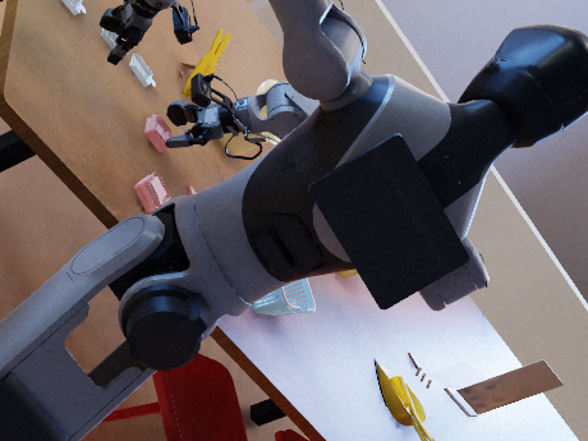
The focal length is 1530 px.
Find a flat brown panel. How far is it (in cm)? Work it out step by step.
Pixel: (500, 389)
Endpoints: (448, 396), (545, 361)
Apparent span = sqrt((545 - 448)^2 + (396 - 361)^2) = 103 px
Actual span: about 27.8 cm
Distance = focal length * actual span / apparent span = 1530 * 27.8 / 103 = 413.0 cm
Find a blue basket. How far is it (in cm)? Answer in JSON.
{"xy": [281, 308], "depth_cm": 324.8}
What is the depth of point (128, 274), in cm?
268.5
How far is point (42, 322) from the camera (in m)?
2.667
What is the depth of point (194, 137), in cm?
311.9
